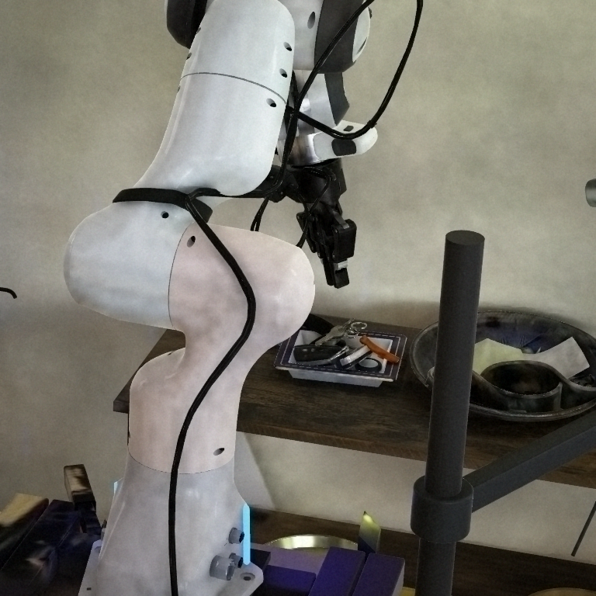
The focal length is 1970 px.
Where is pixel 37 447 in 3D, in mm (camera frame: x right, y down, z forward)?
(-403, 231, 3047)

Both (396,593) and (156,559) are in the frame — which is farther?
(396,593)

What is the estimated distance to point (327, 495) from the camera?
2958 millimetres

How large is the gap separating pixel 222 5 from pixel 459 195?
0.814m

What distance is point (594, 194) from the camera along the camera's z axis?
2104 millimetres

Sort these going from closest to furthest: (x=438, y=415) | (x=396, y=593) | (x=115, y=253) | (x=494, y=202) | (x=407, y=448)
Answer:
(x=438, y=415), (x=115, y=253), (x=396, y=593), (x=407, y=448), (x=494, y=202)

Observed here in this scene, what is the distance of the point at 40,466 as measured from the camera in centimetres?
306.0

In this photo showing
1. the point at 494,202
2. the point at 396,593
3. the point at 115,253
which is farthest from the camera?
the point at 494,202

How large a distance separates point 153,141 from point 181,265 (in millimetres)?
922

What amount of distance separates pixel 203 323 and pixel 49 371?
44.08 inches

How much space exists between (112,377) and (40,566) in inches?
35.23

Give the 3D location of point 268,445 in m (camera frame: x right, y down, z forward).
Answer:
(-0.045, 0.220, 2.948)

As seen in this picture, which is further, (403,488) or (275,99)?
(403,488)

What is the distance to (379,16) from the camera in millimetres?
2650

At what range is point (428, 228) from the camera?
275.2 centimetres

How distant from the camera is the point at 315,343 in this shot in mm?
2635

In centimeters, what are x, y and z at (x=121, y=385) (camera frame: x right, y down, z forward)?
(-26.6, 13.2, 296.9)

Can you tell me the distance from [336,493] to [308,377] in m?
0.376

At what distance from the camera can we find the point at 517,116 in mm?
2658

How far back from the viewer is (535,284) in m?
2.747

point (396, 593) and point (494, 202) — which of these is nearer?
point (396, 593)

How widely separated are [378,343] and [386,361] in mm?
67

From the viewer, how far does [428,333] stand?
8.801ft
